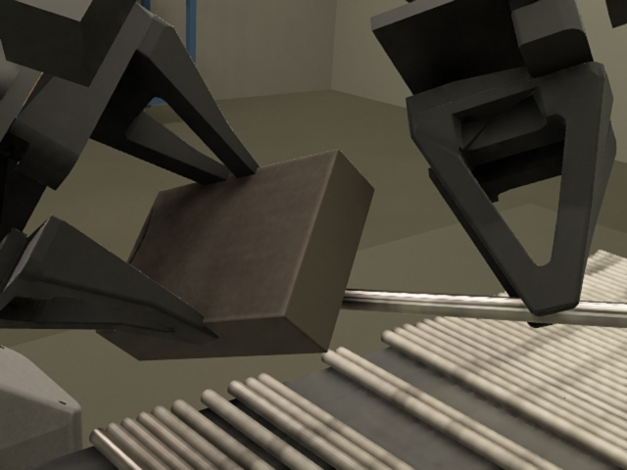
- Report the depth value at the steel rod at <517, 306>. Answer in m. Format: JSON
- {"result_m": 0.271}
- 0.2 meters: is the spot at pixel <231, 161> farther than that from the camera? Format: JSON
- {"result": true}
- For this image, is the camera closer to the dark brown block at <280, 234> or not, when compared with the spot at pixel <12, 421>? Format: JSON
- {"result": true}
- Checking: how far is the spot at pixel <342, 187> from my camera right now? Answer in m. Format: JSON
- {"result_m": 0.295}
- Estimate the true distance between the spot at pixel <582, 305> and the spot at pixel <134, 153>. Answer in m. Format: JSON
- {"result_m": 0.181}
- Camera-wise, the spot at pixel <472, 304> or the spot at pixel <134, 153>, which is closer? Format: JSON
- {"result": "spot at pixel <472, 304>"}
